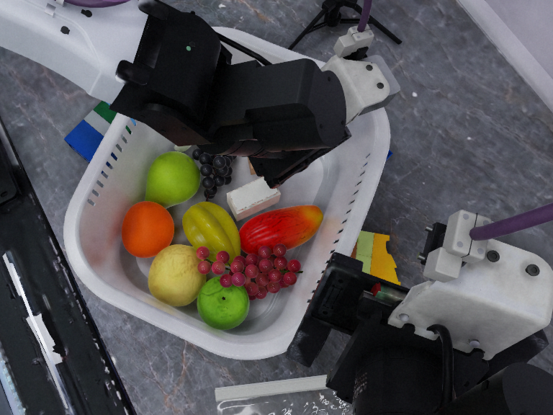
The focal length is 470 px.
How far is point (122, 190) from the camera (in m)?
0.577
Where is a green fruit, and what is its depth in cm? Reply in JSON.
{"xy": [230, 306], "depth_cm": 55.6}
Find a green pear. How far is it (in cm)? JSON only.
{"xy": [163, 189], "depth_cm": 59.3}
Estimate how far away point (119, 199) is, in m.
0.578
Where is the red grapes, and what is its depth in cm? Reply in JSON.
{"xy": [235, 277], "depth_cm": 54.5}
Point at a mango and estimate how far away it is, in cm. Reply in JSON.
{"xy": [276, 225], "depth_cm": 58.6}
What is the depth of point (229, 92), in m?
0.357
